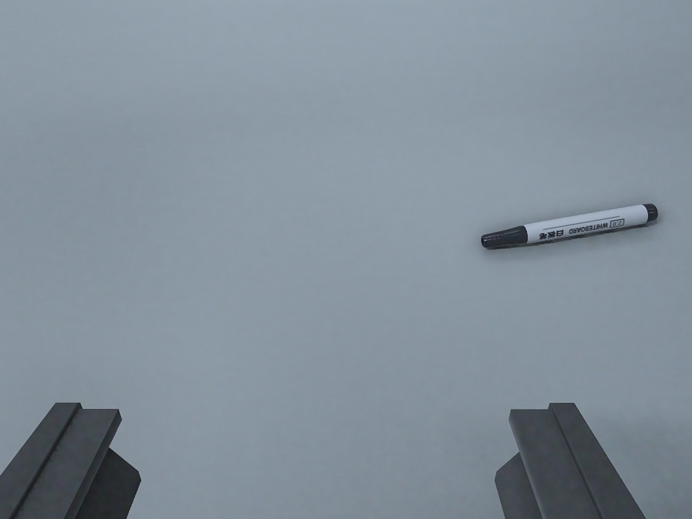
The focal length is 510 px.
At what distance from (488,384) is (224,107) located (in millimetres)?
308

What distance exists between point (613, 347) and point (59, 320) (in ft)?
1.36

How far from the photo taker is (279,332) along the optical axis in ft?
1.26

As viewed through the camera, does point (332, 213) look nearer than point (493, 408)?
No

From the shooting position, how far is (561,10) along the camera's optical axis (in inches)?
17.79

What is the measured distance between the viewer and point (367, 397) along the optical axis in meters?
0.37

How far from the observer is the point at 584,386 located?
1.218ft

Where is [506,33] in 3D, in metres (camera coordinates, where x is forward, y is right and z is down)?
(0.447, 0.140, -0.197)

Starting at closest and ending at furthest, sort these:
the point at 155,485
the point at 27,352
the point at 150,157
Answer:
the point at 155,485, the point at 27,352, the point at 150,157

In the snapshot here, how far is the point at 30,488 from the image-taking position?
8.2cm

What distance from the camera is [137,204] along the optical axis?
0.41 m

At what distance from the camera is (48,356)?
0.38 m

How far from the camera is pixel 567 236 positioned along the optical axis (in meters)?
0.39

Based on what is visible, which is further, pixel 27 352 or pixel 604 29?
pixel 604 29

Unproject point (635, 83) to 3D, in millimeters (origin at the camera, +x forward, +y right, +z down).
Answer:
(432, 244, -149)

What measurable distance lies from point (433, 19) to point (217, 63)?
19.4 cm

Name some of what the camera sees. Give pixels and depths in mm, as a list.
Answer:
- white marker (512, 234): 387 mm

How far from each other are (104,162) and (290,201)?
0.520 feet
